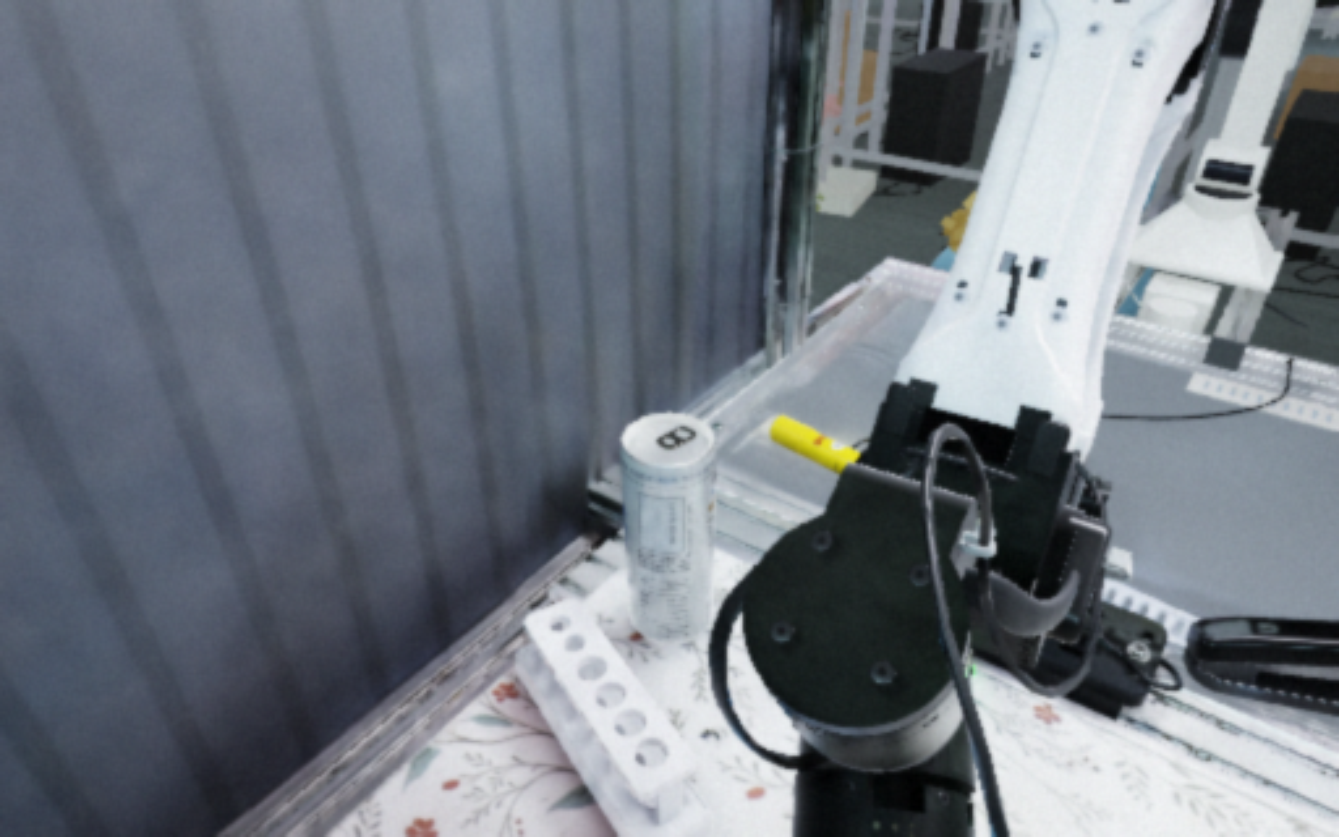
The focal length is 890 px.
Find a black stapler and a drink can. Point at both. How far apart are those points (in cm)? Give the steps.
Black stapler: at (1311, 657), depth ≈ 51.2 cm
Drink can: at (676, 550), depth ≈ 52.8 cm
Gap across the image ≈ 37.2 cm
Depth gap = 52.8 - 51.2 = 1.6 cm
Total distance = sqrt(gap across the image^2 + depth gap^2) = sqrt(37.2^2 + 1.6^2) = 37.2 cm
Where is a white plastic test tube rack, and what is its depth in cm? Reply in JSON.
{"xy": [605, 699], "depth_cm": 52.4}
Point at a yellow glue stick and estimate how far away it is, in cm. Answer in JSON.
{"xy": [812, 443], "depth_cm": 73.2}
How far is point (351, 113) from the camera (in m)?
0.436
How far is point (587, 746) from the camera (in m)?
0.498
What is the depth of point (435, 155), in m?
0.486
